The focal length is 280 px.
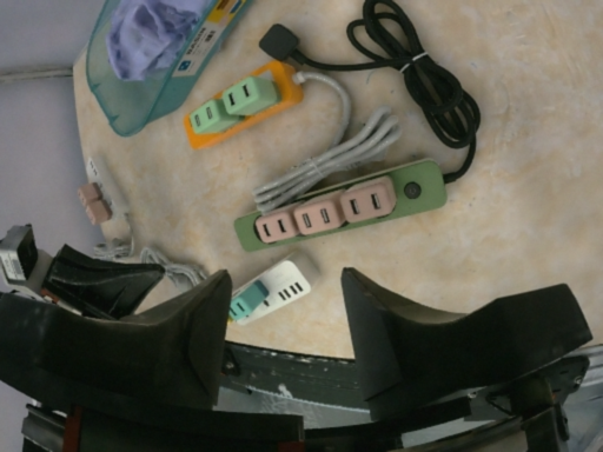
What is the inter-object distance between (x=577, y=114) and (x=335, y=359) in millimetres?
453

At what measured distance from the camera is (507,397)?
27.2 centimetres

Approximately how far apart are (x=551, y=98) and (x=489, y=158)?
100mm

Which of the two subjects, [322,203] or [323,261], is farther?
[323,261]

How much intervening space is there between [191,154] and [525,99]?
42.7 centimetres

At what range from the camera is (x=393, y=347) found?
0.071 metres

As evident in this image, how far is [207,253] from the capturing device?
0.430m

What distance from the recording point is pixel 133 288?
255mm

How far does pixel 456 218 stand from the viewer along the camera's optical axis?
261 millimetres

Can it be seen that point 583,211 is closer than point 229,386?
Yes

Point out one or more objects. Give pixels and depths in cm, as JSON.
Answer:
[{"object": "teal plug", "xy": [239, 305], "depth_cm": 32.5}, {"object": "white power strip", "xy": [295, 267], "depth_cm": 32.6}, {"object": "pink plug", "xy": [280, 225], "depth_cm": 26.2}]

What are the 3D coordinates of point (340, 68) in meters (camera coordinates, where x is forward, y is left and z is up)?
(0.247, -0.039, 0.157)

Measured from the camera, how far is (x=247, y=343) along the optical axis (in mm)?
463

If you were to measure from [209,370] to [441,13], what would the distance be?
1.109 feet

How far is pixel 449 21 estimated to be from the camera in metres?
0.198

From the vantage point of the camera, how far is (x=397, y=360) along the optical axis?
6.7cm

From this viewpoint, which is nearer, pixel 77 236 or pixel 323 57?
pixel 323 57

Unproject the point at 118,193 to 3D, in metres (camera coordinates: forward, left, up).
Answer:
(0.485, 0.374, 0.066)
